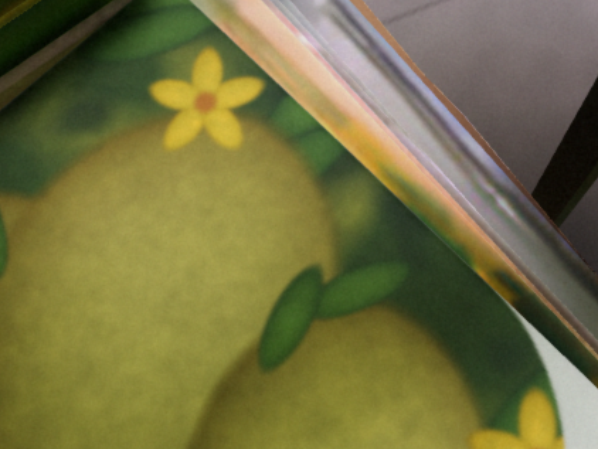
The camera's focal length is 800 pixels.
What is the depth value of the surface at (335, 46) (millimetres)? Format: JSON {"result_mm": 270}
Tell me how far it is between the surface at (166, 292) and the surface at (337, 422). Measure in millimetres. Format: JSON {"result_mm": 54}
Compute the depth of the surface at (166, 292) in camera coordinates. Measure in millimetres. Format: JSON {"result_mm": 202}
camera-to-surface at (495, 116) minus camera-to-surface at (118, 156) (millimetres)? Format: JSON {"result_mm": 980}
